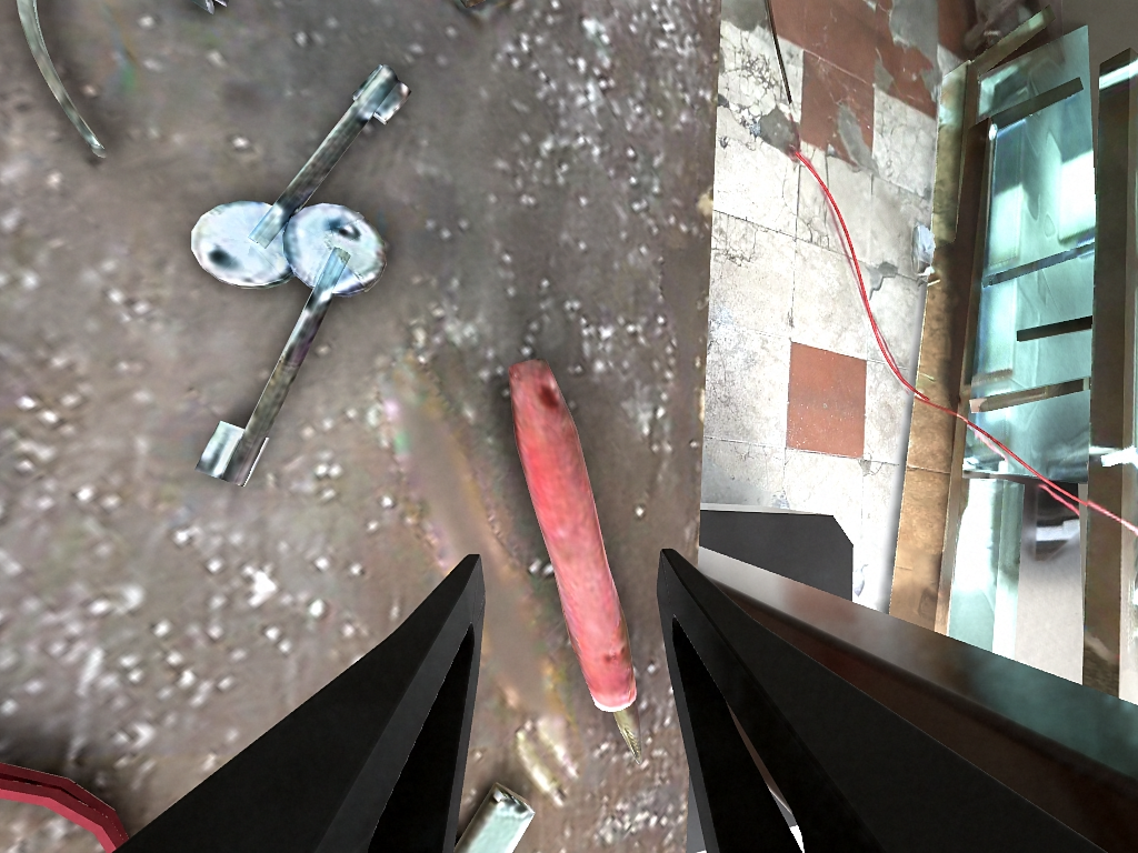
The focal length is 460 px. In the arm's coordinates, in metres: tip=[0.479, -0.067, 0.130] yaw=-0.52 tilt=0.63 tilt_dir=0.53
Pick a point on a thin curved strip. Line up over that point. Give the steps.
Thin curved strip: pixel (26, 14)
Where the gripper would land: (517, 538)
Error right in the image ≈ -0.122 m
Error up in the image ≈ 0.136 m
Image right, in the arm's axes = (cos(yaw), sin(yaw)) = (cos(-0.52), sin(-0.52)) = (0.868, -0.497)
Image up, in the arm's axes = (-sin(yaw), cos(yaw)) = (0.497, 0.868)
Move = error right × image right + error up × image up = -0.122 × (0.868, -0.497) + 0.136 × (0.497, 0.868) = (-0.038, 0.179) m
Target = tip + move = (0.479, -0.067) + (-0.038, 0.179) = (0.441, 0.112) m
Distance to move = √((-0.038)² + 0.179²) = 0.183 m
Lined up before moving (within 0.02 m)? 0.183 ≥ 0.02, so no
